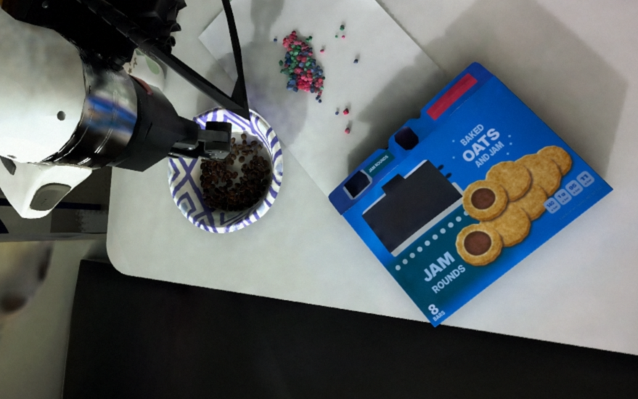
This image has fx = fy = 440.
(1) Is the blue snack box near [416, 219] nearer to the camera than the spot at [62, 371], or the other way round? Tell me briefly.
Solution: Looks like the blue snack box near [416, 219].
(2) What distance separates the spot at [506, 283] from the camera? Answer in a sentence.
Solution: Its depth is about 44.1 cm.
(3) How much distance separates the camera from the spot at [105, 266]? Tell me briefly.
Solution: Looks like 94.1 cm.
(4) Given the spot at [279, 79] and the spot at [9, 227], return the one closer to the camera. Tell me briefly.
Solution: The spot at [279, 79].
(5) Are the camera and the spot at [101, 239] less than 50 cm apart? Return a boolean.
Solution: false
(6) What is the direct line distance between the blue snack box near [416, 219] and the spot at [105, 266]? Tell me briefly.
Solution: approx 76.1 cm
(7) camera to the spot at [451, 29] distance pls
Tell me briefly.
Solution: 47.2 cm, roughly.
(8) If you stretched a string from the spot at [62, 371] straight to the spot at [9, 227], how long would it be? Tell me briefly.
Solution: Around 101.6 cm.
